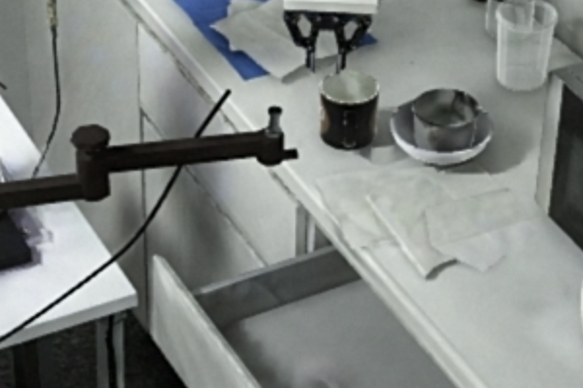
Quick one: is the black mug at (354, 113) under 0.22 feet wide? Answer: Nope.
